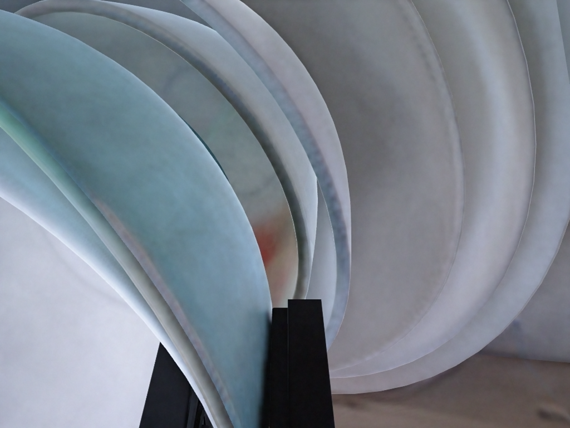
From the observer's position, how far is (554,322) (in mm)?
230

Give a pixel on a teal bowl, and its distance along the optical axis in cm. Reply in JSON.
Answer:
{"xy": [216, 305], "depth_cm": 9.6}

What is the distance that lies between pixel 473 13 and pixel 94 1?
0.284 ft

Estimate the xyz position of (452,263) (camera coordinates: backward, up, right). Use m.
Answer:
(-0.168, -0.013, 0.044)

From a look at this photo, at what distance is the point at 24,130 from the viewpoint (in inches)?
3.13

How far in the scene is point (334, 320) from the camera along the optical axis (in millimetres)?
161

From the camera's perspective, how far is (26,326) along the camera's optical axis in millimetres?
179

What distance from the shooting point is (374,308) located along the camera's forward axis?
0.201 meters

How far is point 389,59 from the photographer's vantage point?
160 millimetres

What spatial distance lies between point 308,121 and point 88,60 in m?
0.048

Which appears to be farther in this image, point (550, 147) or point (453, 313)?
point (453, 313)

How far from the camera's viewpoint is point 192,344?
86mm

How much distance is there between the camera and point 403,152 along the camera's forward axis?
176mm

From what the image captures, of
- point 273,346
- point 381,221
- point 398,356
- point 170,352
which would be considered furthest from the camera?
point 398,356

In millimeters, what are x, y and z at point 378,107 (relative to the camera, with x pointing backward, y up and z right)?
(-178, 29, 26)

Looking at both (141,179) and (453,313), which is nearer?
(141,179)

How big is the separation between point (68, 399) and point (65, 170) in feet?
0.377

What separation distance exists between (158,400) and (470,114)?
0.353ft
